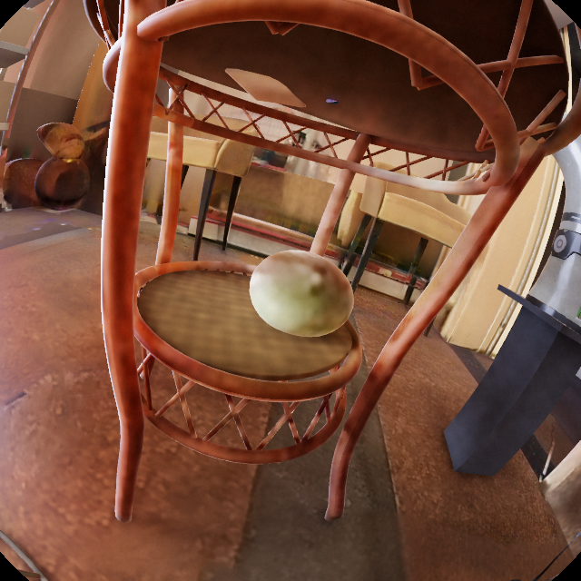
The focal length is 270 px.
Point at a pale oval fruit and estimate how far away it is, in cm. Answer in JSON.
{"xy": [300, 292], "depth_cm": 24.4}
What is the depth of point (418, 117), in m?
0.231
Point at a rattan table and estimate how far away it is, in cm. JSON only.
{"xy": [462, 103], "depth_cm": 15.7}
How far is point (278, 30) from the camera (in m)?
0.069
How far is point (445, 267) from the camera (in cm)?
19.6
